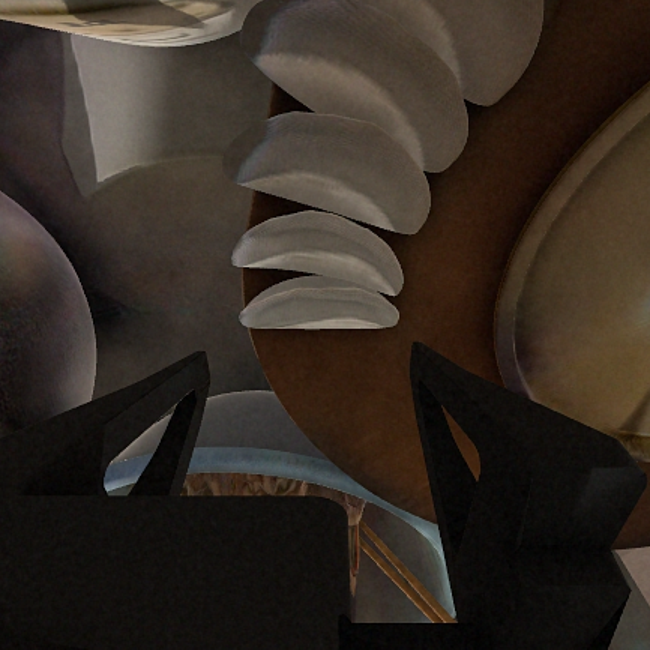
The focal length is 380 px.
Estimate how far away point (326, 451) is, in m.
0.209
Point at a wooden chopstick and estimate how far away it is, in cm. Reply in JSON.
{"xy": [430, 602], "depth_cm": 32.6}
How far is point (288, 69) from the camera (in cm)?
11.5
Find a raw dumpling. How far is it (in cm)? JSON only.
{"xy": [275, 306], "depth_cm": 14.8}
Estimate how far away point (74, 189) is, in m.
0.277
